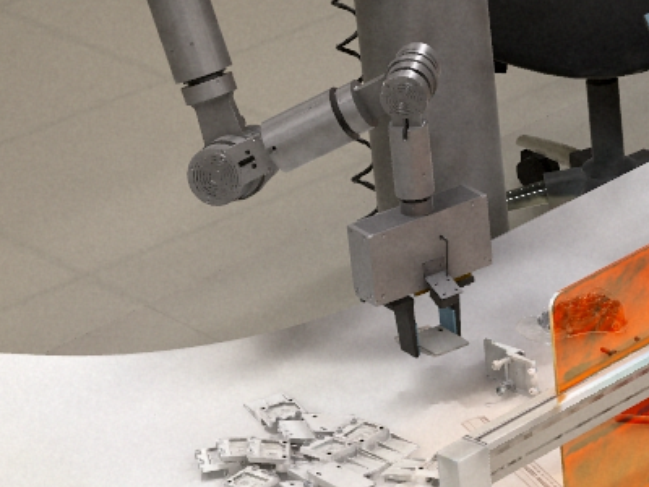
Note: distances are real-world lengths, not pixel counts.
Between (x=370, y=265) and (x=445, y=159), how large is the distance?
47.5 centimetres

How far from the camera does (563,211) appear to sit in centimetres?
439.2

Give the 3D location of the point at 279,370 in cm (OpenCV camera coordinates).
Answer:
(-5.0, 14.1, 409.0)

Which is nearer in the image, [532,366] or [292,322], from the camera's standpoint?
[532,366]

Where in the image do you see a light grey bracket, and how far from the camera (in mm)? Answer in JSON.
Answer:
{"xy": [287, 406], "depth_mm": 3984}

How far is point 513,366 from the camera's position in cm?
396.9

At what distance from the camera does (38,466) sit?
3.945m

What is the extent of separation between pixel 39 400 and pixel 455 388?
1.530ft

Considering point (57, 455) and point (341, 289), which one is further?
point (341, 289)

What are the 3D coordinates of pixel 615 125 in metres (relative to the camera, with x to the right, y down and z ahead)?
(0.466, -0.188, 5.888)

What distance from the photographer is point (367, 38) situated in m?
4.321

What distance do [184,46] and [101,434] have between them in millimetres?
431

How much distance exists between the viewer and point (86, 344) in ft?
19.334

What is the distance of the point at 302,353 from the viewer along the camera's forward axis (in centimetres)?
412.4

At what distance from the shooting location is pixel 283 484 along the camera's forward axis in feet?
12.493

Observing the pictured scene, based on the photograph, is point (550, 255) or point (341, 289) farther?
point (341, 289)

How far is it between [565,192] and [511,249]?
1.629 meters

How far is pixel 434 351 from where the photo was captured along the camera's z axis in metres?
3.960
